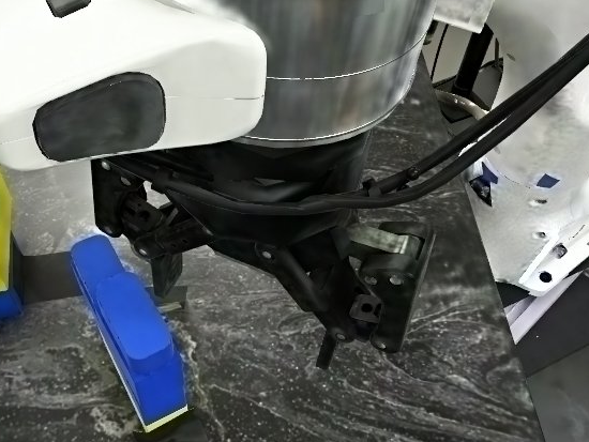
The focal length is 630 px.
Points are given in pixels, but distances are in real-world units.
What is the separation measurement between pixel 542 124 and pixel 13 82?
0.497m

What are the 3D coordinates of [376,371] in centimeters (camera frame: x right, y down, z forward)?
(6.5, 12.1, 50.1)

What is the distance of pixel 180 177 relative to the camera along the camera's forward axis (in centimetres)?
20.9

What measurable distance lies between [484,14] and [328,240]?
9.8 centimetres

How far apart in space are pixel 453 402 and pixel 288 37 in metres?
0.412

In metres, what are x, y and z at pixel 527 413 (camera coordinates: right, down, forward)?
(0.179, 0.150, 0.491)

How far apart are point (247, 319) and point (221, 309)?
2.4 centimetres

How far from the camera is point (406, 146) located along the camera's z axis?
0.657m

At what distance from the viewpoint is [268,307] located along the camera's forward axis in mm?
529

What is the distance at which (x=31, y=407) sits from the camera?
18.05 inches

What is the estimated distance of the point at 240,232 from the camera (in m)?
0.214

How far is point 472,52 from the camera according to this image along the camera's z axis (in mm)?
907

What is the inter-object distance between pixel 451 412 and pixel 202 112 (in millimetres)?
400

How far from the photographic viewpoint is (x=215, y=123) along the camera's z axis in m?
0.160

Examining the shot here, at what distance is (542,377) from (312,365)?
0.342 meters

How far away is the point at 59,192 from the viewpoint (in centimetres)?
58.5

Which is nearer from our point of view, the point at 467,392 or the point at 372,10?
the point at 372,10

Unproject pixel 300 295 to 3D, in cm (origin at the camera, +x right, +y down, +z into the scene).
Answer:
(0.2, 3.1, 26.1)

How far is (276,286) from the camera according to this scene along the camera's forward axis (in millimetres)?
542
